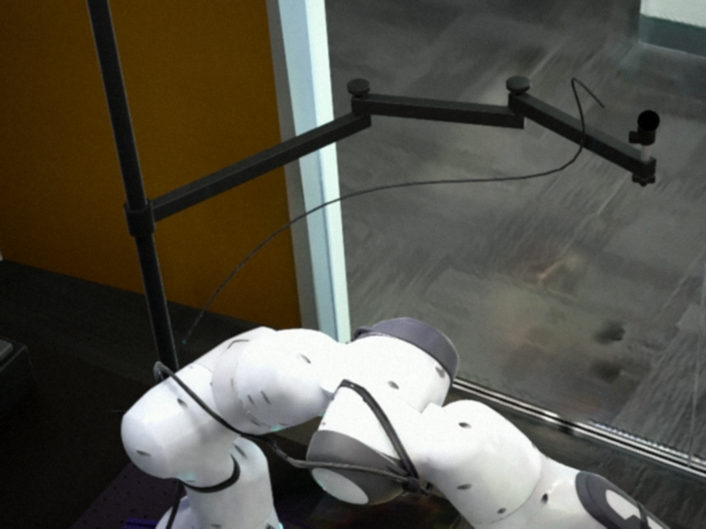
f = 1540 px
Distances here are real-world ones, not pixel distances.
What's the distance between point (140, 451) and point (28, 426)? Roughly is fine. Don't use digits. sixty-eight centimetres
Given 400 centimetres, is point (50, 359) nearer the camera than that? yes
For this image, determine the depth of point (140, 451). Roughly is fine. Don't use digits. one hundred eighty-seven centimetres
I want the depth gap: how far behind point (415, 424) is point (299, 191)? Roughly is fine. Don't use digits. two hundred four centimetres
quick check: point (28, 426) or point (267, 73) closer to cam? point (28, 426)
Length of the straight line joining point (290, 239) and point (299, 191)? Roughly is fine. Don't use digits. seventeen centimetres
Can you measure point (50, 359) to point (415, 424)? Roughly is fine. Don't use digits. one hundred thirteen centimetres
